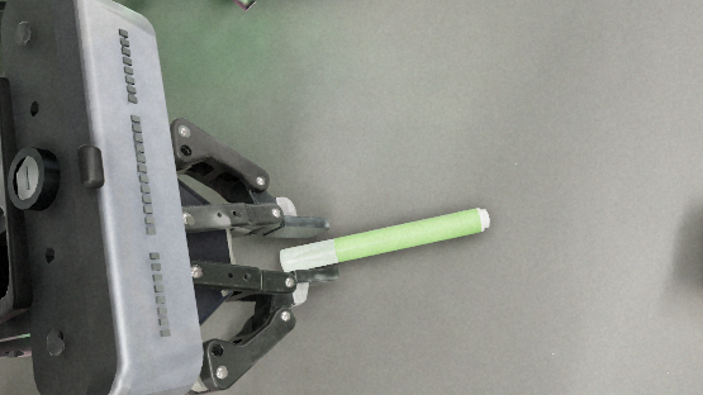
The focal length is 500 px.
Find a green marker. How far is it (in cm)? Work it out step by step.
Position in the image: (390, 242)
Edge pixels: (335, 250), (488, 217)
Size in the image = sqrt((488 - 335)^2 + (250 - 217)^2) = 157 px
Actual size ≈ 9.7 cm
Distance from the camera = focal length * actual size / size in the image = 500 * 9.7 / 157 = 30.9 cm
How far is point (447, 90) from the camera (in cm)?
33.9
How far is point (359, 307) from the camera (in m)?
0.318
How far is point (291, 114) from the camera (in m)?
0.341
